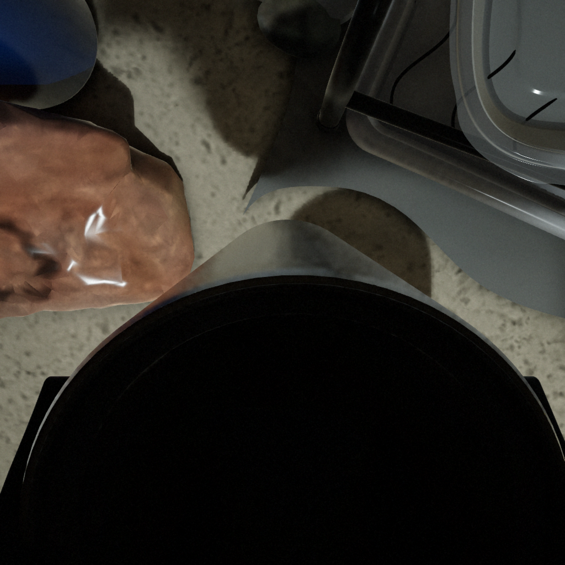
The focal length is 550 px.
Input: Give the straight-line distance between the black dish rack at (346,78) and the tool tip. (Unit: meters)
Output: 0.182 metres.
